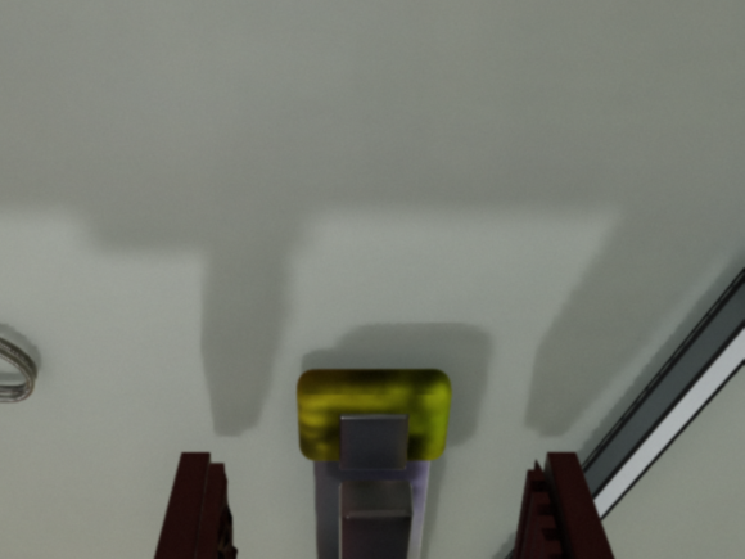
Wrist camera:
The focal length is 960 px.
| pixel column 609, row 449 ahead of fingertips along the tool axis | 0.01 m. |
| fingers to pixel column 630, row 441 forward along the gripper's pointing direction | 0.01 m. |
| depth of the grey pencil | 0.14 m. |
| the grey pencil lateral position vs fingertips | Right by 0.04 m. |
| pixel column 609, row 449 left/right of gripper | Right. |
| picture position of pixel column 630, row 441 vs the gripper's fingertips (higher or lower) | Higher. |
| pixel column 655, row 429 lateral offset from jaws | Right by 0.04 m. |
